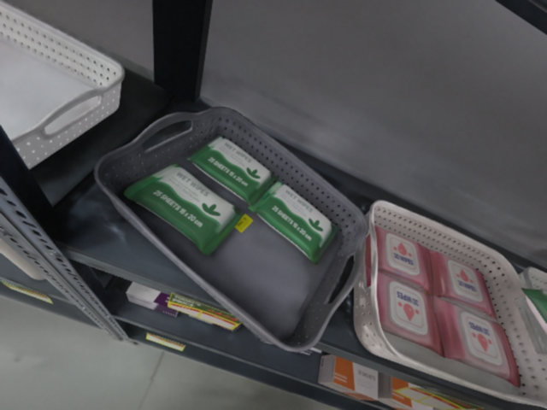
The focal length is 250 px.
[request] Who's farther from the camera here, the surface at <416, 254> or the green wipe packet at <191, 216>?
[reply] Farther: the surface at <416, 254>
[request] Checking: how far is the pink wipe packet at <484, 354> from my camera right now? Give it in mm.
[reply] I'd estimate 389 mm.
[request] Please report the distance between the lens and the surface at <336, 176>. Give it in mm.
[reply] Maybe 557 mm.
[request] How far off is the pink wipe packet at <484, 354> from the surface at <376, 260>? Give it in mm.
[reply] Around 247 mm.
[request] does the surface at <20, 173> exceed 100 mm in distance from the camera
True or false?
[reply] True.
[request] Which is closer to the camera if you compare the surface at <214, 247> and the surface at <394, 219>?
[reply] The nearer one is the surface at <214, 247>.
